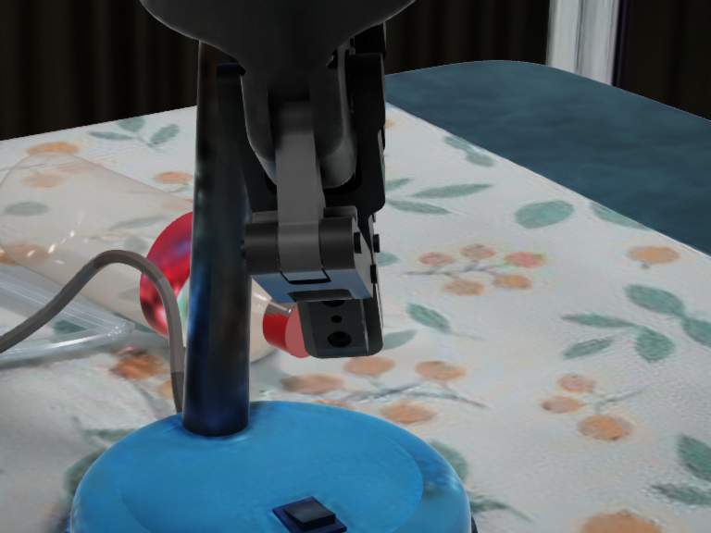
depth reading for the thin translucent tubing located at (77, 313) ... 71.8cm.
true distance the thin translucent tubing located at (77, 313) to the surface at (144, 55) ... 44.2cm.
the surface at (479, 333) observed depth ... 73.2cm.
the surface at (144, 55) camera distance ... 112.9cm.
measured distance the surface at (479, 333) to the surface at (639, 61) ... 61.2cm.
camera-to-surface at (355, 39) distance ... 41.7cm.
